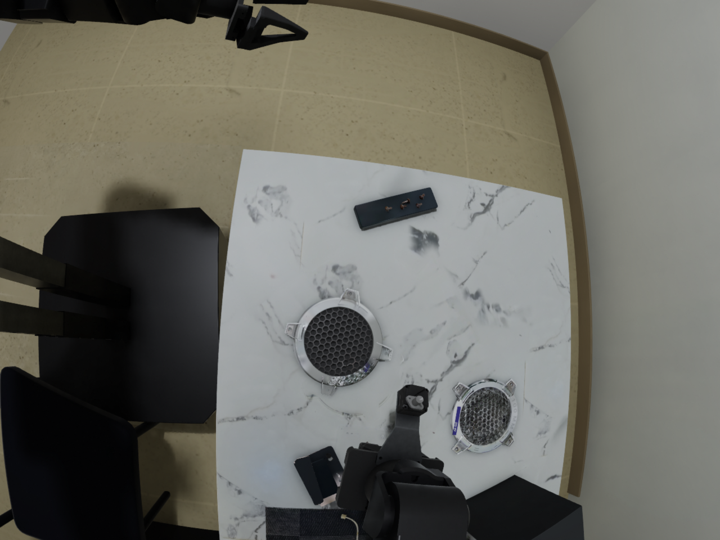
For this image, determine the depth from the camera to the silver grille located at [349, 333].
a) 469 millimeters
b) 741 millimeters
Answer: a
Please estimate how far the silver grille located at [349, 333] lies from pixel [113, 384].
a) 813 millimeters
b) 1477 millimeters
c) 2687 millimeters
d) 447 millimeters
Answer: a
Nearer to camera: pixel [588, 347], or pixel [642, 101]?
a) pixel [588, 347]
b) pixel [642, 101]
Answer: b
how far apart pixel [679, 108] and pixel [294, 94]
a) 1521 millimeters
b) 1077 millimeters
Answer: a
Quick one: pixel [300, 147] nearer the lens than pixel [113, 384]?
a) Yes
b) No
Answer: b
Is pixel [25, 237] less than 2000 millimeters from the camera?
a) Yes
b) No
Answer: a
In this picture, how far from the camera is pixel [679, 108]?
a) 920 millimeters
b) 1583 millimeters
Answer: a
